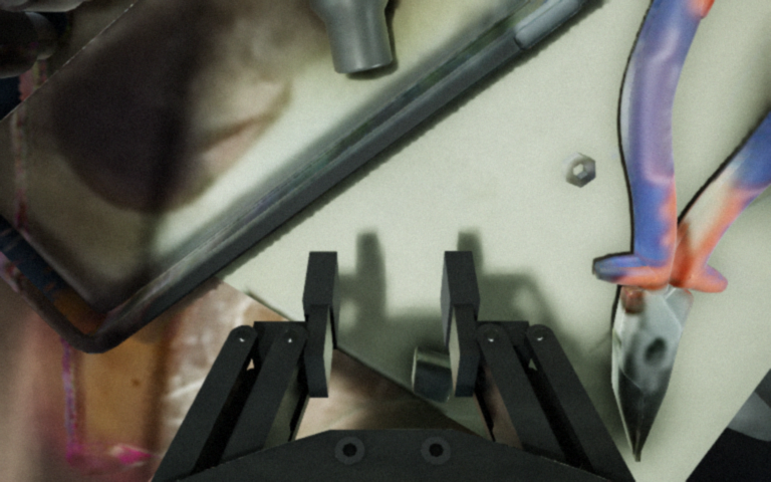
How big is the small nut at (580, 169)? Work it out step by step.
Physical size ≈ 1.2 cm
Edges: (561, 162), (596, 176)
Apparent size = √((596 − 561)² + (176 − 162)²) = 38 px
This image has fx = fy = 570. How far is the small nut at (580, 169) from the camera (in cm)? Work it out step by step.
Distance = focal length × physical size ÷ apparent size = 570 × 1.2 ÷ 38 = 18.0 cm
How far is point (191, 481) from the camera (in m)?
0.095
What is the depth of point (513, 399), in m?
0.111
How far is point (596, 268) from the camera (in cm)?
19.5
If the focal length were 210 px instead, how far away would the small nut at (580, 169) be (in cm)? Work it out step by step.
Distance = focal length × physical size ÷ apparent size = 210 × 1.2 ÷ 38 = 6.6 cm
